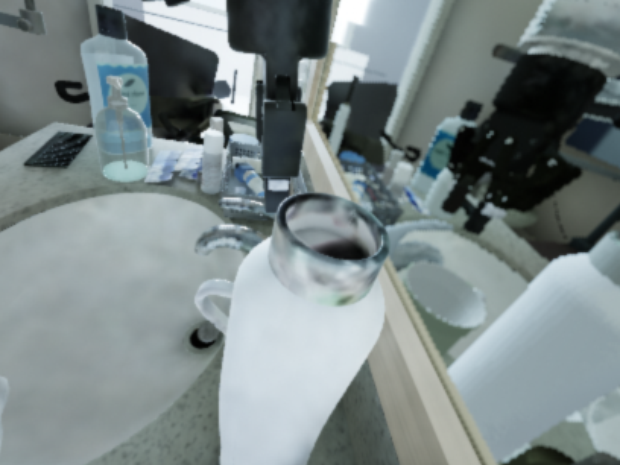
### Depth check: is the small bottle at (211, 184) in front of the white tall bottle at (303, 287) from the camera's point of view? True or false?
false

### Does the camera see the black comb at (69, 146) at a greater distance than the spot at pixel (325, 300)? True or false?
true

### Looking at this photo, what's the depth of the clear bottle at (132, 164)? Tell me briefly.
The camera is 50.1 centimetres from the clear bottle at (132, 164).

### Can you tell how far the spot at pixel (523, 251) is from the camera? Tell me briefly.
I'd say 14.5 centimetres.

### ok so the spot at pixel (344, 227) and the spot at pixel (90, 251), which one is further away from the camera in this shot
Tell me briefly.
The spot at pixel (90, 251) is deeper.

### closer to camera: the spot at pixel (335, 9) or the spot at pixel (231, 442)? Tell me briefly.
the spot at pixel (231, 442)

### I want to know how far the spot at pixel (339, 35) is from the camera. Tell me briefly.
Looks like 47.3 centimetres.

